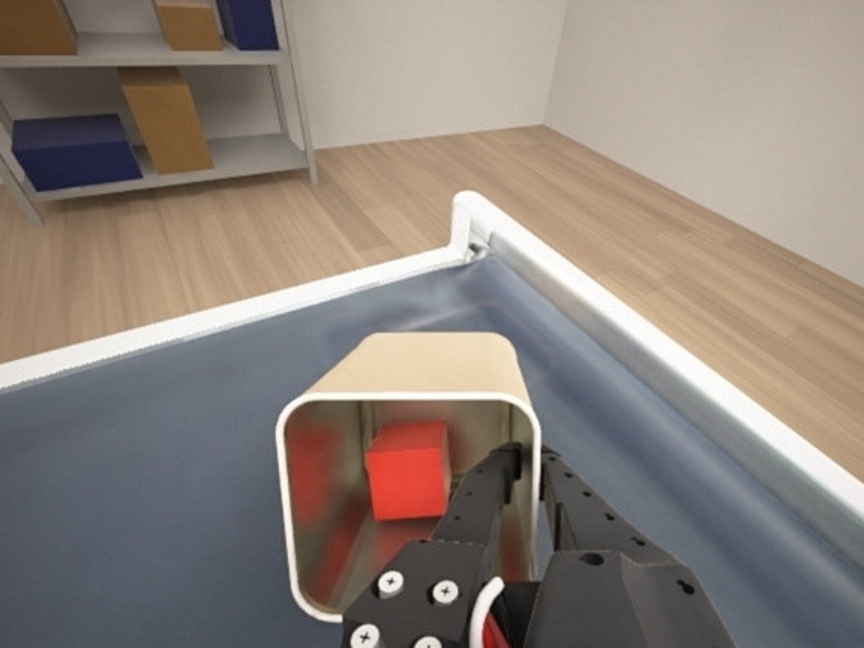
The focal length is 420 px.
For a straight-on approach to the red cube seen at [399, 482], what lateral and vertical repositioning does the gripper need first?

3.6cm left, 2.3cm down.

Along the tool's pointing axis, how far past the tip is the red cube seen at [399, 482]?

1.2cm.

